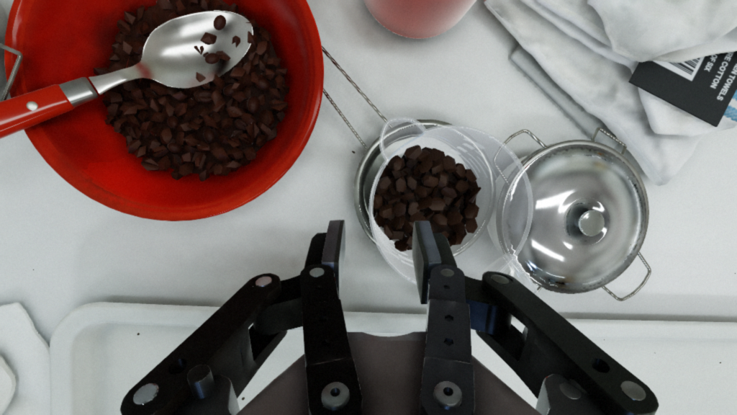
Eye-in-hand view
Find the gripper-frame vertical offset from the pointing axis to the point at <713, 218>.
down by 45 millimeters
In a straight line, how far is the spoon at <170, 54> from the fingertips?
171 millimeters
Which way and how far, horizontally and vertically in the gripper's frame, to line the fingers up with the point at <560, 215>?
right by 110 millimeters / down by 11 millimeters
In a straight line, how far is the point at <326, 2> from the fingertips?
173 millimeters
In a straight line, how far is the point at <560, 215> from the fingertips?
118 millimeters
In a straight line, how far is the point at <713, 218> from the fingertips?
284 millimeters
